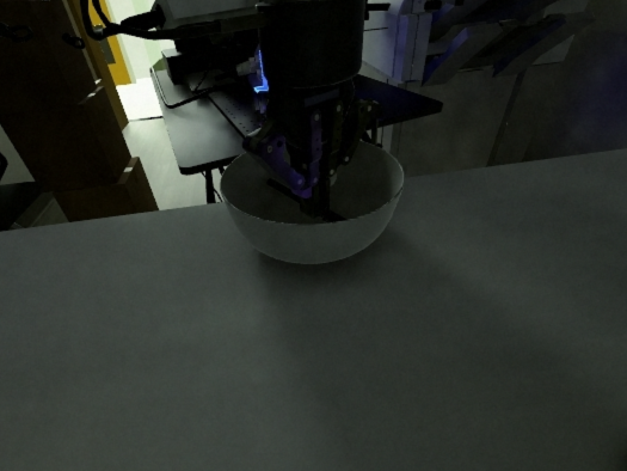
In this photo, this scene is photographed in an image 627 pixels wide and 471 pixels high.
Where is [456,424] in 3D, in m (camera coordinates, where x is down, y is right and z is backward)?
(0.111, 0.082, -0.202)

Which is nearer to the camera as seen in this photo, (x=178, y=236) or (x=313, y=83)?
(x=313, y=83)

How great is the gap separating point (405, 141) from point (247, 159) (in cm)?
104.0

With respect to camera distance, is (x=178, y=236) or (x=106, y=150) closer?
(x=178, y=236)

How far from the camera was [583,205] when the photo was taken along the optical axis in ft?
1.231

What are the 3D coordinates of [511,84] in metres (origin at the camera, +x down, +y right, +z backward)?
(-0.539, 0.696, -1.262)

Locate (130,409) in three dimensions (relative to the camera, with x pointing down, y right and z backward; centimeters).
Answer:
(11.4, -12.1, -20.3)

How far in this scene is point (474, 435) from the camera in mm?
197

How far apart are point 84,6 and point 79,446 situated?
260mm

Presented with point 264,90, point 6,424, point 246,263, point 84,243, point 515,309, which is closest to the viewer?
point 6,424

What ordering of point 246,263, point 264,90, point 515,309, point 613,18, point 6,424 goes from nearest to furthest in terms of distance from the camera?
point 6,424, point 515,309, point 246,263, point 264,90, point 613,18

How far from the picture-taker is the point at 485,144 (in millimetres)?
1397

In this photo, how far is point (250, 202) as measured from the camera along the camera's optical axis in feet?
1.179

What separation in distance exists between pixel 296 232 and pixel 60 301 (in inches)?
8.90

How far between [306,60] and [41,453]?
295 mm

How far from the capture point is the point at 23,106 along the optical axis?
1142 millimetres

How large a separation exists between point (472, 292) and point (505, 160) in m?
1.362

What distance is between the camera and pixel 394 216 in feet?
1.200

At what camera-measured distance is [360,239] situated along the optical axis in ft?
0.894

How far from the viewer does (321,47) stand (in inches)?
8.32

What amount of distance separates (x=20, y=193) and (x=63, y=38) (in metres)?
1.390

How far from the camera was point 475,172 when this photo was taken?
43.6 centimetres

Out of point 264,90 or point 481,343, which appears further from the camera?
point 264,90
